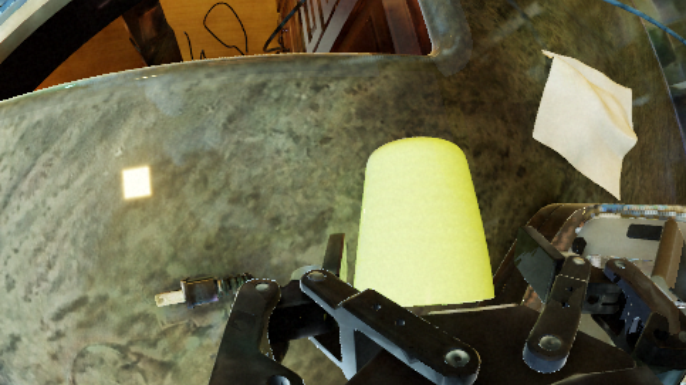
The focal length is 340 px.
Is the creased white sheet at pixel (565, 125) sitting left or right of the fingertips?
It's right for the creased white sheet at pixel (565, 125).

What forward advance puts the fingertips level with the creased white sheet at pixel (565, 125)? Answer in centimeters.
Approx. 13.7 centimeters.

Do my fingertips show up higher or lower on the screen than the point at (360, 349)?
The fingertips are higher in the photo.

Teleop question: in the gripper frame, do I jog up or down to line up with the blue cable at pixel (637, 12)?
For pointing at the blue cable at pixel (637, 12), the required vertical shift in the tool frame is up.

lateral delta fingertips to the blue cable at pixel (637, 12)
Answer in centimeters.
32.5 centimeters right, more or less.

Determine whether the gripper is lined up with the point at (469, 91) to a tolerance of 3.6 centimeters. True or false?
False.

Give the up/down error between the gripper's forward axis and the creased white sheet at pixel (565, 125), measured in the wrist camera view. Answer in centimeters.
Shift 4.9 centimeters up to line up.

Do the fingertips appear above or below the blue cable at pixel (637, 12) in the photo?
In the photo, the fingertips are below the blue cable at pixel (637, 12).

